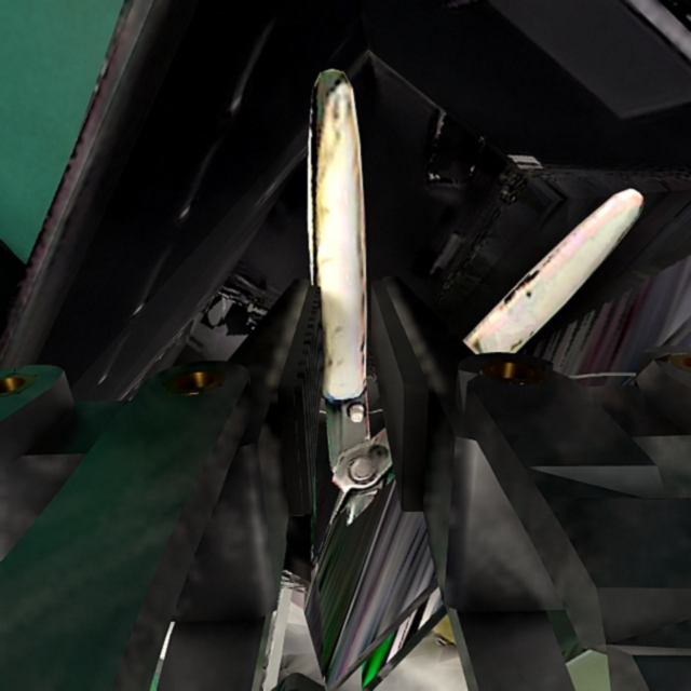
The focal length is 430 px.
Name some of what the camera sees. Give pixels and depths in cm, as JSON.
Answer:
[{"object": "white handled cutter", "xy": [328, 242], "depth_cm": 10.1}]

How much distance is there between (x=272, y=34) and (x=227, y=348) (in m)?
0.142

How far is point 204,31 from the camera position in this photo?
0.293 feet

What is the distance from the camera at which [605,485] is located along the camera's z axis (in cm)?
2.8

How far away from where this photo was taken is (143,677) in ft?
0.064

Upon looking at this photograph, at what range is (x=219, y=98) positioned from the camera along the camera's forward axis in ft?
0.350

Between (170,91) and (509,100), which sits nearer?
(170,91)

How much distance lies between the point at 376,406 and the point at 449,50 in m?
0.152

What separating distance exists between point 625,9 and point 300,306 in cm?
7.5

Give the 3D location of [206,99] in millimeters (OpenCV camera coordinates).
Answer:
(-33, -58, 103)

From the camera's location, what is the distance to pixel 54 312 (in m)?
0.097

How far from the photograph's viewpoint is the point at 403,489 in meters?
0.059

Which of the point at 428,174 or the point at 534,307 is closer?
the point at 534,307

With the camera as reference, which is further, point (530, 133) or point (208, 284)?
point (208, 284)

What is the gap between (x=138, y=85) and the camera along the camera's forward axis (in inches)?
3.03

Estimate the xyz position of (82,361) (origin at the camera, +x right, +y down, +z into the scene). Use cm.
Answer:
(-7.5, 0.4, 12.2)

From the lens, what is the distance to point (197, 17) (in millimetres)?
85
